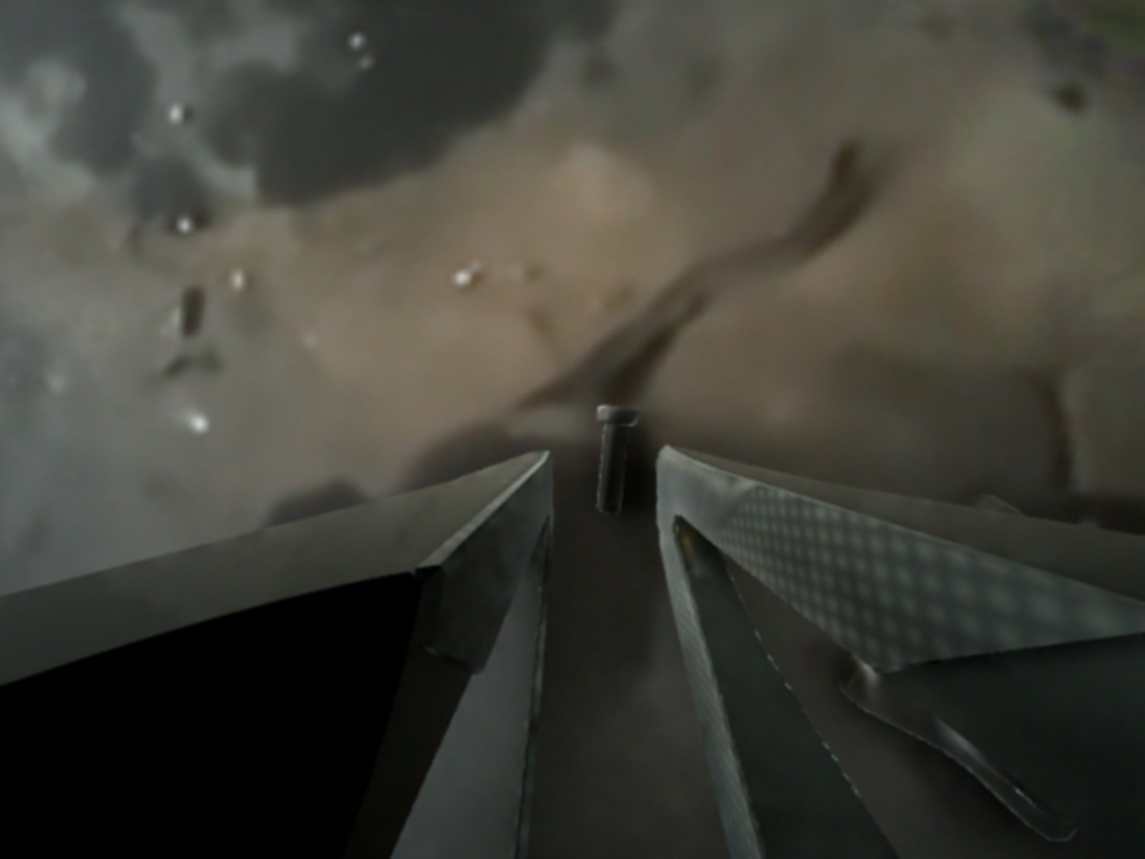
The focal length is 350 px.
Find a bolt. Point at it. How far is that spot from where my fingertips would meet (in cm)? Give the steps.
Where the fingertips would meet: pixel (606, 477), depth ≈ 7.3 cm
Bolt: pixel (609, 414), depth ≈ 7.6 cm
Ahead = object depth - fingertip depth = 7.6 - 7.3 = 0.3 cm
Right of the fingertips ≈ 0.1 cm
Down from the fingertips ≈ -1.3 cm
Total distance = √(ahead² + right² + down²) = √(0.3² + 0.1² + (-1.3)²) = 1.3 cm
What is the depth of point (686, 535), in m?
0.06
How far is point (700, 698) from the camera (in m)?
0.05
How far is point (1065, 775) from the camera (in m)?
0.01
